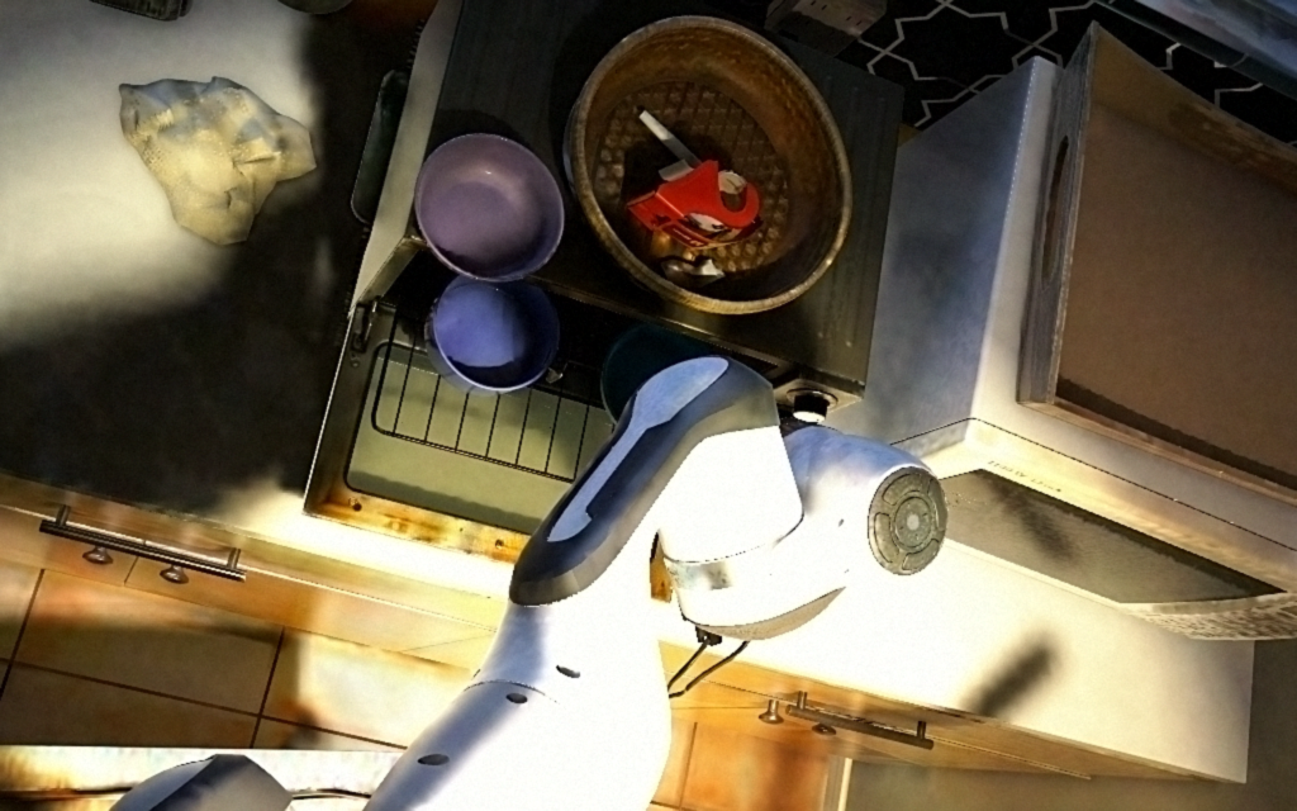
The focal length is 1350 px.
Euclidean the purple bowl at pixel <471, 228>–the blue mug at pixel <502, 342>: 5.3 inches.
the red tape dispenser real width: 3.3 inches.
